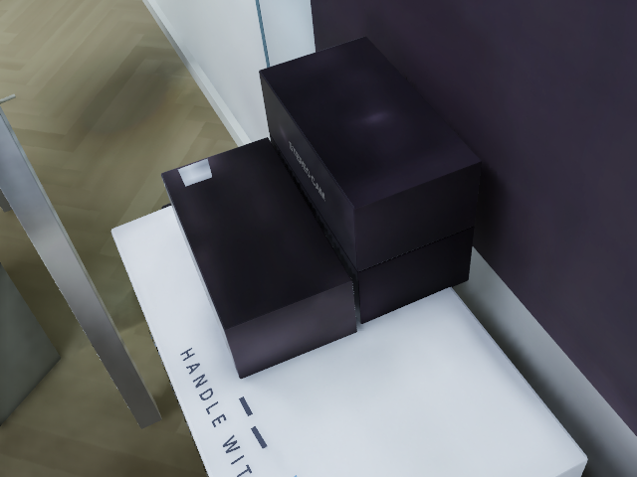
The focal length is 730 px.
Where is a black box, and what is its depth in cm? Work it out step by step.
Location: (336, 100)
Endpoints: (304, 187), (431, 106)
Size in the image = √((431 − 304)² + (187 − 106)²) = 151 px
Physical size ≈ 13.0 cm
Depth = focal length × physical size / size in the image = 730 × 13.0 / 151 = 62.8 cm
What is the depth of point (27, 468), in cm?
118.3
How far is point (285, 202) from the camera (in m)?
0.652
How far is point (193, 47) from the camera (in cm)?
178.7
